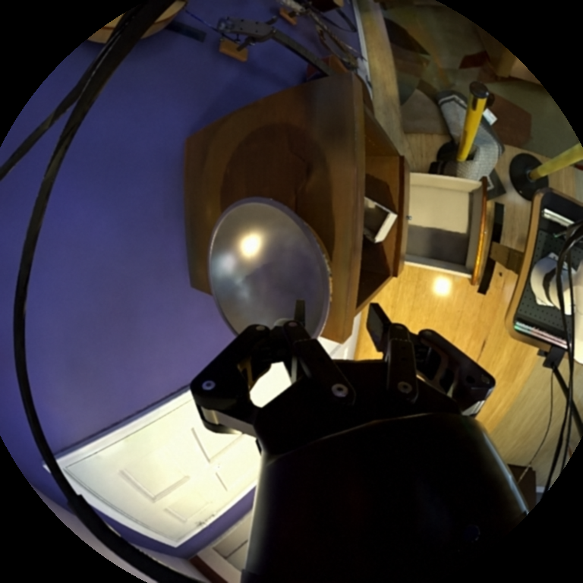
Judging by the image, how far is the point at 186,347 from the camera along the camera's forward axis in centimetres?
56.5

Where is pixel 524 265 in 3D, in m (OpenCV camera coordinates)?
(0.805, -0.090, 0.466)

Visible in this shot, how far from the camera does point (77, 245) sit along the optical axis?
29.0 centimetres

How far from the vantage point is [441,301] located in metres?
1.427

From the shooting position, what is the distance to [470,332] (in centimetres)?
132.1

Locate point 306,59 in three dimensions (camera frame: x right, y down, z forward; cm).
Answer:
(4.7, -73.0, 43.2)

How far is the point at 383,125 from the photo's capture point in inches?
50.39

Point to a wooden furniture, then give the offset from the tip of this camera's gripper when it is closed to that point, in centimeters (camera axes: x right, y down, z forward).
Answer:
[401,236], offset (26.8, -16.8, 38.0)

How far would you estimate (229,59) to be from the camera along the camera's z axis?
0.394m

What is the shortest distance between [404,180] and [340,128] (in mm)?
391

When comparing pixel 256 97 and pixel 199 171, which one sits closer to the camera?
pixel 199 171

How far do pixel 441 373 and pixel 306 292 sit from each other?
225 millimetres

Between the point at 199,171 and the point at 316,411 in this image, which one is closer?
the point at 316,411

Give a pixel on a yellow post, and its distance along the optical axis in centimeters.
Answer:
[464,146], 71.3 centimeters

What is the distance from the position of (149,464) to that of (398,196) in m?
1.132

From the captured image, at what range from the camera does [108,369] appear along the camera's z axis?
38.0 centimetres

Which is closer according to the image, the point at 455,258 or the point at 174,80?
the point at 174,80

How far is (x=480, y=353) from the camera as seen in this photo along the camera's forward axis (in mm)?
1288

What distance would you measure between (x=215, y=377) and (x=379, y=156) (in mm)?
648
